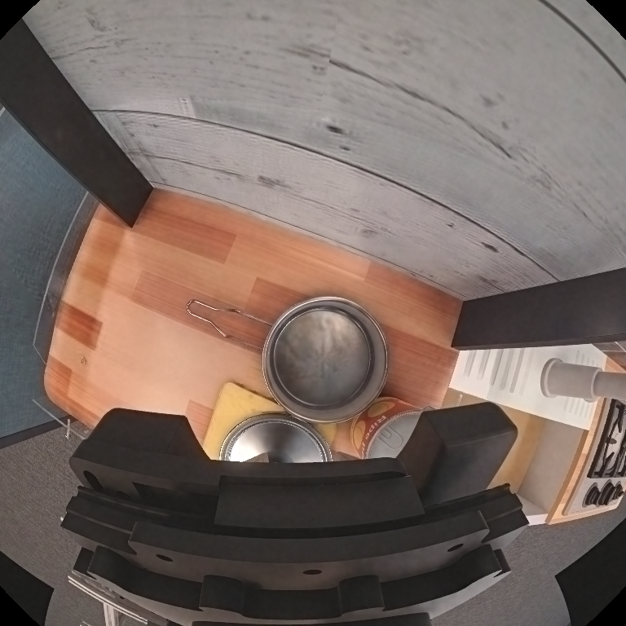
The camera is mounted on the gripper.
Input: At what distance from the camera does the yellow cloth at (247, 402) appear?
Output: Around 221 millimeters
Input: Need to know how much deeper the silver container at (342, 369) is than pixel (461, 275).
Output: Around 37 millimeters
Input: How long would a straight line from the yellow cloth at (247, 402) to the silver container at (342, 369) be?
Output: Around 83 millimeters
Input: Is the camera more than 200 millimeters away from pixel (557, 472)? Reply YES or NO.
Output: YES
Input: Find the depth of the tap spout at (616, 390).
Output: Around 154 millimeters
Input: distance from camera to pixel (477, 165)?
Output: Around 89 millimeters
